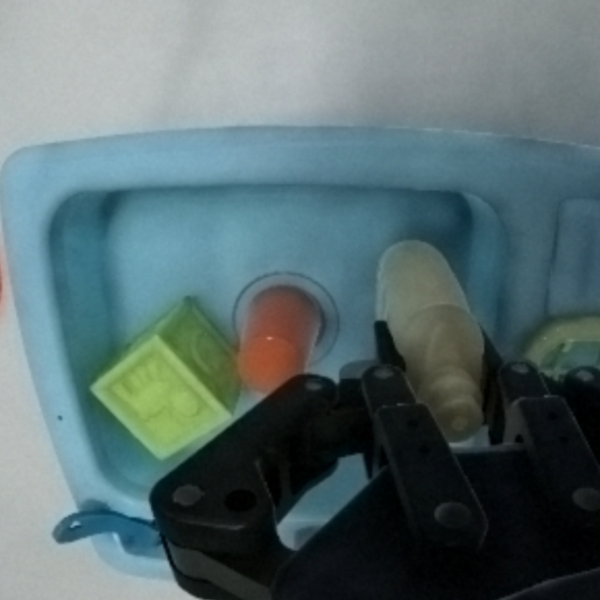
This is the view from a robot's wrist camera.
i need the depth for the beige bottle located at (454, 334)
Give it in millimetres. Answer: 131
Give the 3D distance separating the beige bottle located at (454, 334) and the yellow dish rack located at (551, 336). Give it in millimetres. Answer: 78
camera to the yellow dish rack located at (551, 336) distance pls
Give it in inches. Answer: 7.0
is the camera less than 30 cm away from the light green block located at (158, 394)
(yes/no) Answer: Yes.
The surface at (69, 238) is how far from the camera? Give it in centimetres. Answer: 20.9
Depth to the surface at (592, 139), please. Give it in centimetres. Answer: 24.2
